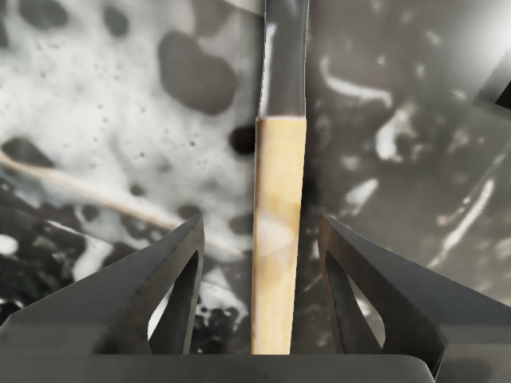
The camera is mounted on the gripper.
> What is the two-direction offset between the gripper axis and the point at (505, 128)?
92 mm right, 38 mm up.
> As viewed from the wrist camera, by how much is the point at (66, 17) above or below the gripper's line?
74 mm up.
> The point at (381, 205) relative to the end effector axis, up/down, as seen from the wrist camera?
4 mm up.
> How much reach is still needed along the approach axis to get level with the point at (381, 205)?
~10 mm.
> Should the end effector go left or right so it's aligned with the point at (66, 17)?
Left.
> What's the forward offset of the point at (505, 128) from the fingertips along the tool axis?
~12 mm.
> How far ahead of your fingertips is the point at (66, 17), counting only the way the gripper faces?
~18 mm.
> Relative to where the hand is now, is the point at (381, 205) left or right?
Right.
